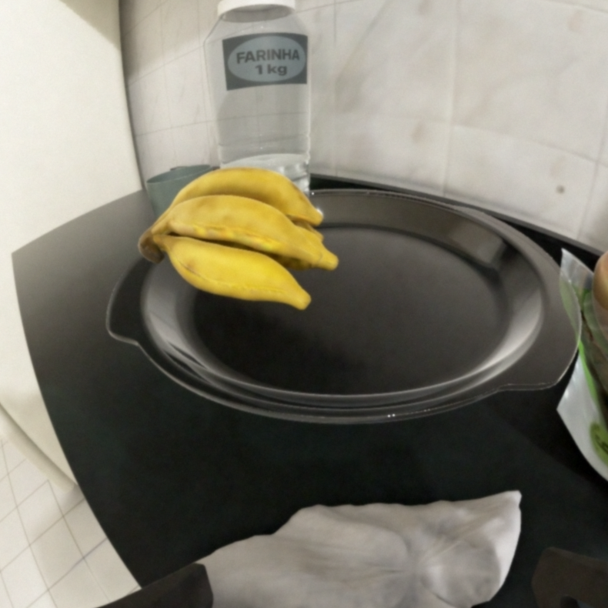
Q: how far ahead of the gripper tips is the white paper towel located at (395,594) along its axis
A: ~7 mm
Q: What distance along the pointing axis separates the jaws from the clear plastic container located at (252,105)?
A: ~252 mm
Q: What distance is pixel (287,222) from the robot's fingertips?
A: ~205 mm
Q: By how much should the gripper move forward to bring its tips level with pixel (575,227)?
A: ~226 mm
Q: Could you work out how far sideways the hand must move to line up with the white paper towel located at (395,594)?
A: right 5 mm
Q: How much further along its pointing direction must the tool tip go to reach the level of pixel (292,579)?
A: ~8 mm
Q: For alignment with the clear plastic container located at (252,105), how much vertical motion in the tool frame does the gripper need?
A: up 294 mm
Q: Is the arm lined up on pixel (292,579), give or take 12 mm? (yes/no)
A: no
